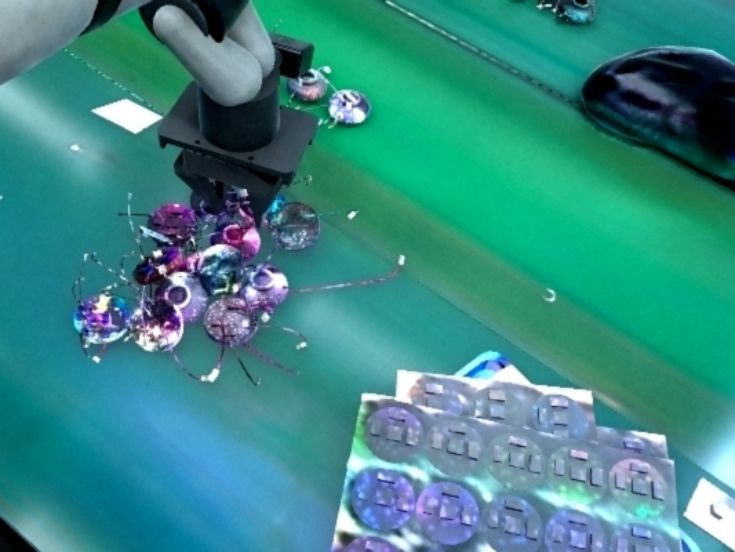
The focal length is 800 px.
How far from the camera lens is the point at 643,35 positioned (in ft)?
3.126

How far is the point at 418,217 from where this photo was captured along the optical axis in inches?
28.94

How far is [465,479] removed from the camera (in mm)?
533

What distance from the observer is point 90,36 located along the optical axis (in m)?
0.829

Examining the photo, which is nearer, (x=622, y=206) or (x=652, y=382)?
(x=652, y=382)

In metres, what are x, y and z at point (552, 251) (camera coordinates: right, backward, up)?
(0.168, -0.730, 0.022)

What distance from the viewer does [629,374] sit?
660mm

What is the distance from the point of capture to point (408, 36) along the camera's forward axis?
896 mm

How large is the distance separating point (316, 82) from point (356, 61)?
0.074m

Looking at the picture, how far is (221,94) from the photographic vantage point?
20.33 inches

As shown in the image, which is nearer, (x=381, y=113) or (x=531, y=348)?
(x=531, y=348)

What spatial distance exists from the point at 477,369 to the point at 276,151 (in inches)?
8.86

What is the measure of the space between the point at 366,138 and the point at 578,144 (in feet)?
0.723

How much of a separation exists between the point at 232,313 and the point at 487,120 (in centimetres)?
35.9

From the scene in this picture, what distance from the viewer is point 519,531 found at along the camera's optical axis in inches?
20.18

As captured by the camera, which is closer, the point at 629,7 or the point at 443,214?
the point at 443,214

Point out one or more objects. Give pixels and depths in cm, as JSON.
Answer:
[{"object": "circuit panel", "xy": [556, 403], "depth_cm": 57.9}, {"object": "black bag", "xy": [637, 94], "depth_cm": 82.4}]

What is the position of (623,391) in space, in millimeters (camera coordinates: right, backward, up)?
(208, -650, -93)
